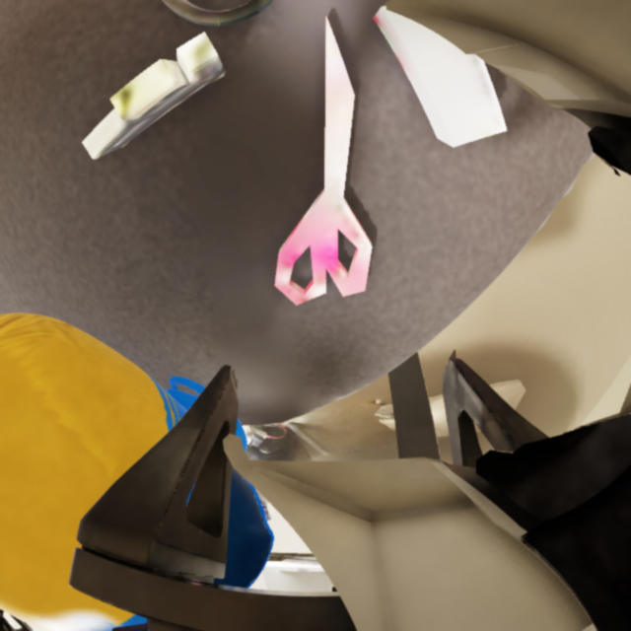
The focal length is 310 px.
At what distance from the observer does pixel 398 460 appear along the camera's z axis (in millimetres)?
16

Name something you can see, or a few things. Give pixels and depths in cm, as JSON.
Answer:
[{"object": "pink handled scissors", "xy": [332, 204], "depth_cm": 15.0}, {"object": "grey ring", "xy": [210, 18], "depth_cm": 8.6}]

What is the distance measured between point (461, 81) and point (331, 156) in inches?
2.72

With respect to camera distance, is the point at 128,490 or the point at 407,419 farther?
the point at 407,419

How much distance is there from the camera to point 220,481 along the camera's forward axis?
9.3 cm

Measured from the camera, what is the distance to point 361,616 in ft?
0.034

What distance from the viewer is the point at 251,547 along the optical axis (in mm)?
333

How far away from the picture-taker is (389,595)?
12mm

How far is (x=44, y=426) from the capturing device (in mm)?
103

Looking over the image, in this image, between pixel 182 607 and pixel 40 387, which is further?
pixel 40 387

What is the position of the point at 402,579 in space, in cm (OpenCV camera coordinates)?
(0.5, 1.5, 1.3)

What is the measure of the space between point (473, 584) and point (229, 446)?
1.7 centimetres

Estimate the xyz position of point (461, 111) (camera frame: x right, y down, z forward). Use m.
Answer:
(0.060, -0.084, 0.100)

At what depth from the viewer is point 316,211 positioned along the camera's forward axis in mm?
153

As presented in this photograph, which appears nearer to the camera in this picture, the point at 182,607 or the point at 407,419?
the point at 182,607

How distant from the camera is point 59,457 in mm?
101

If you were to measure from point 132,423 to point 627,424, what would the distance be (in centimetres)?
19.0

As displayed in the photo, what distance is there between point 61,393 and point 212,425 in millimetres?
107
